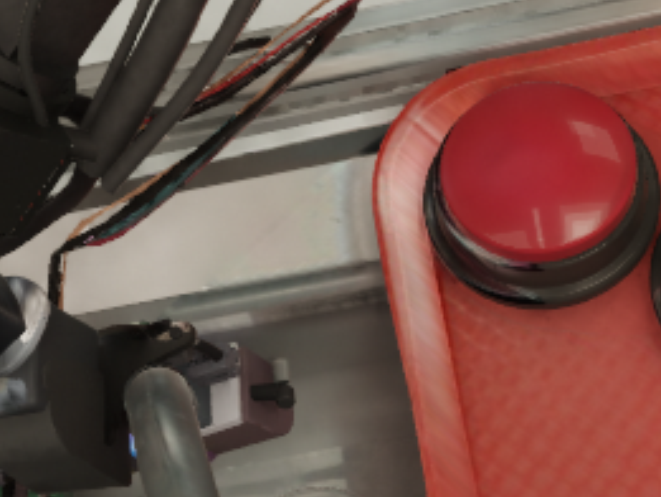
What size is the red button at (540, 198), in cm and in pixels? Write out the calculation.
Actual size ≈ 8.4 cm
Endpoints: (458, 281), (622, 117)
Apparent size = √((622 − 458)² + (281 − 117)²) = 232 px
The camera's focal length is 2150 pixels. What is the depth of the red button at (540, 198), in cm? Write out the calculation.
Depth = focal length × actual size / apparent size = 2150 × 8.4 / 232 = 77.8 cm
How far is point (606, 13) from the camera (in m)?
0.82
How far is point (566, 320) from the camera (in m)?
0.78
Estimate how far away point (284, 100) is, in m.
0.82
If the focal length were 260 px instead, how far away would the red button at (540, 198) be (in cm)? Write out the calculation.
Depth = focal length × actual size / apparent size = 260 × 8.4 / 232 = 9.4 cm
